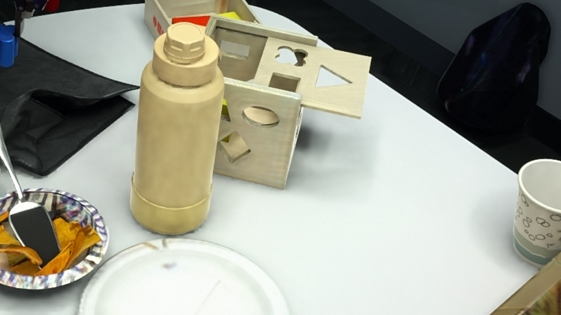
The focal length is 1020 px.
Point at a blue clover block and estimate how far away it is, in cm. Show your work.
Position in the image: (1, 39)
Edges: (0, 23), (0, 65)
Size in the image = 65 - 23 = 42 px
Physical size ≈ 4.9 cm
Depth = focal length × physical size / size in the image = 1020 × 4.9 / 42 = 119.0 cm
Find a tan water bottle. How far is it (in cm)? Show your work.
Position in the image: (163, 208)
Edges: (135, 144), (215, 152)
Size in the image = √((215 - 135)² + (152 - 144)²) = 80 px
Physical size ≈ 8.8 cm
Depth = focal length × physical size / size in the image = 1020 × 8.8 / 80 = 112.2 cm
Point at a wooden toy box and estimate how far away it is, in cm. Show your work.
Position in the image: (275, 136)
Edges: (259, 184), (292, 31)
Size in the image = √((292 - 259)² + (184 - 31)²) = 157 px
Physical size ≈ 19.5 cm
Depth = focal length × physical size / size in the image = 1020 × 19.5 / 157 = 126.7 cm
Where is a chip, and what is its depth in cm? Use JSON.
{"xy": [30, 256], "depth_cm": 105.6}
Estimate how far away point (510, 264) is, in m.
1.183
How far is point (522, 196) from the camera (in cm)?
114.6
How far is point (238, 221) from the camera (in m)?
1.197
